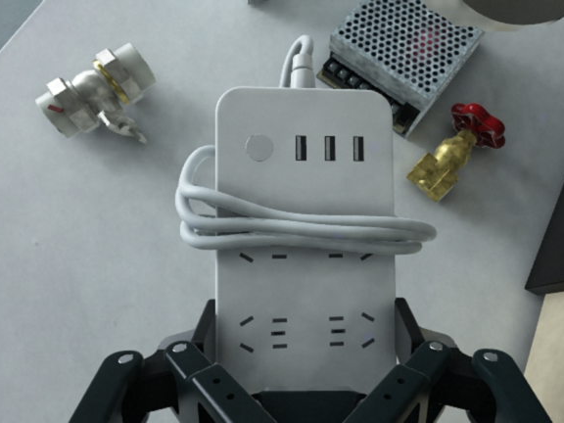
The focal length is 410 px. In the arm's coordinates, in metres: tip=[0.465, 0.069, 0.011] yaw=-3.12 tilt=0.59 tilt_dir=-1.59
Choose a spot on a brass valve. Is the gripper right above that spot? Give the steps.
Brass valve: pixel (438, 173)
Where the gripper would land: (300, 312)
Error right in the picture ~ 0.107 m
Error up in the picture ~ 0.105 m
Picture right, in the arm's axes = (cos(yaw), sin(yaw)) = (cos(-3.12), sin(-3.12)) = (-1.000, -0.022)
Picture up, in the arm's axes = (-sin(yaw), cos(yaw)) = (0.022, -1.000)
Move = error right * picture right + error up * picture up = 0.107 * (-1.000, -0.022) + 0.105 * (0.022, -1.000) = (-0.105, -0.107) m
New position = tip + move = (0.465, 0.069) + (-0.105, -0.107) = (0.360, -0.038) m
Length of the move = sqrt((-0.105)**2 + (-0.107)**2) = 0.150 m
Lined up (within 0.02 m)? 0.150 >= 0.02, so no
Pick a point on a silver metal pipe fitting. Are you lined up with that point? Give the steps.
Silver metal pipe fitting: pixel (126, 74)
Where the gripper would land: (300, 312)
Error right in the picture ~ -0.138 m
Error up in the picture ~ 0.180 m
Picture right, in the arm's axes = (cos(yaw), sin(yaw)) = (cos(-3.12), sin(-3.12)) = (-1.000, -0.022)
Picture up, in the arm's axes = (-sin(yaw), cos(yaw)) = (0.022, -1.000)
Move = error right * picture right + error up * picture up = -0.138 * (-1.000, -0.022) + 0.180 * (0.022, -1.000) = (0.142, -0.177) m
New position = tip + move = (0.465, 0.069) + (0.142, -0.177) = (0.607, -0.108) m
Length of the move = sqrt(0.142**2 + (-0.177)**2) = 0.227 m
Lined up (within 0.02 m)? 0.227 >= 0.02, so no
